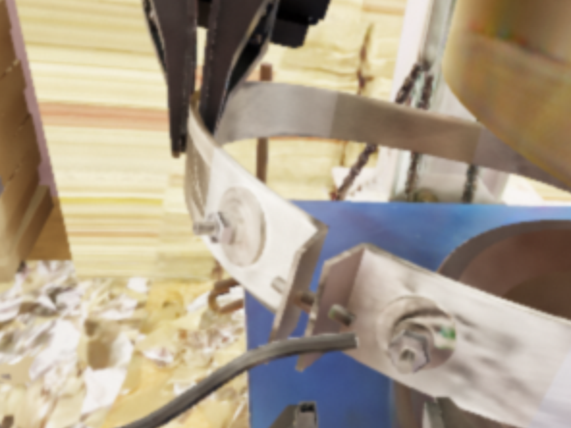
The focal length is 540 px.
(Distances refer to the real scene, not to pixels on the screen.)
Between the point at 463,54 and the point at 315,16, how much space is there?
0.351 ft

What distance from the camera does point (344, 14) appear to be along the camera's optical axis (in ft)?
4.487

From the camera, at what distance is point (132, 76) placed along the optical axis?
141.8 cm

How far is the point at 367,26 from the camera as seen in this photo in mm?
1340

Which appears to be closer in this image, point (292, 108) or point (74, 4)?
point (292, 108)

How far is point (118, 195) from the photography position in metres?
1.577

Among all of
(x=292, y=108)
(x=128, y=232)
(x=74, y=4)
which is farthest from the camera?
(x=128, y=232)

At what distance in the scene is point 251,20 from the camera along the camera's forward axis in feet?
0.701

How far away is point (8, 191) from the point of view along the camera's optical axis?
66.27 inches

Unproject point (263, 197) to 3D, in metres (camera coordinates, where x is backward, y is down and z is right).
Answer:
(-0.152, -0.004, -0.005)

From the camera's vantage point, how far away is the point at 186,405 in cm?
10.6

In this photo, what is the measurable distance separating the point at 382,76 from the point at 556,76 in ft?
4.338

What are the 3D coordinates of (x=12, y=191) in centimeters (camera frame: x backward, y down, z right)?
(-171.3, -4.7, -76.4)

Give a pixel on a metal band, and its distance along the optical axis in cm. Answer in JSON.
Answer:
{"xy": [465, 340], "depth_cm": 12.0}

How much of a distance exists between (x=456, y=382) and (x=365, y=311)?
0.028m

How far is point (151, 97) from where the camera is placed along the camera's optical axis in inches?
56.86

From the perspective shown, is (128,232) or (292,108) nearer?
(292,108)

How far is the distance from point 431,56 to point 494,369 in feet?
1.235
